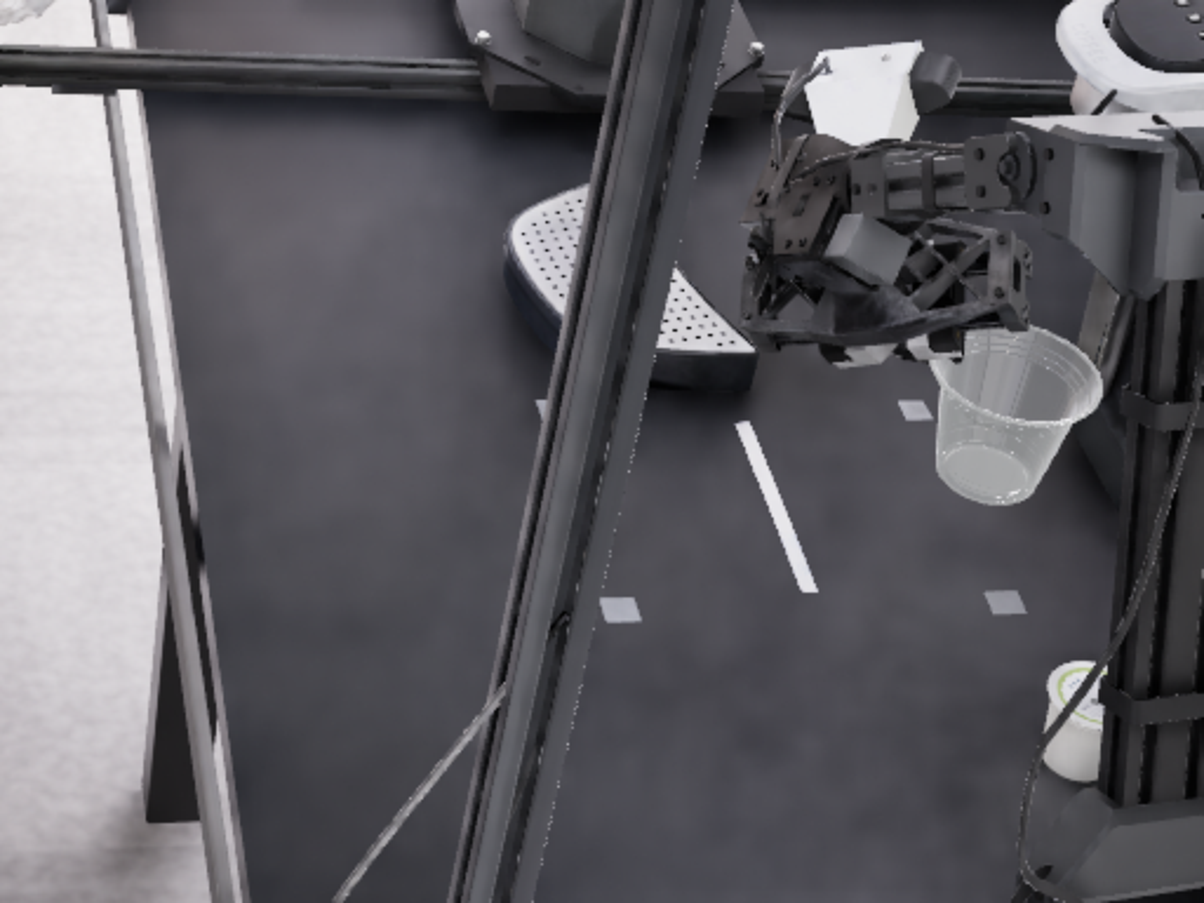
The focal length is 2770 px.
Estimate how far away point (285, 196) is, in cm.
169.9
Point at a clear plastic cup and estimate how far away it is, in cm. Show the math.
Position in the image: (988, 443)
Opposite edges: (938, 420), (1093, 410)
Size in the image = sqrt((1093 - 938)^2 + (420 - 410)^2) = 155 px
Physical size ≈ 8.4 cm
Distance = focal length * physical size / size in the image = 2770 * 8.4 / 155 = 150.1 cm
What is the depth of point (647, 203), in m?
0.669
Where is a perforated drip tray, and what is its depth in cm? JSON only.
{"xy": [720, 372], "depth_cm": 159.7}
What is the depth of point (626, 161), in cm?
65.3
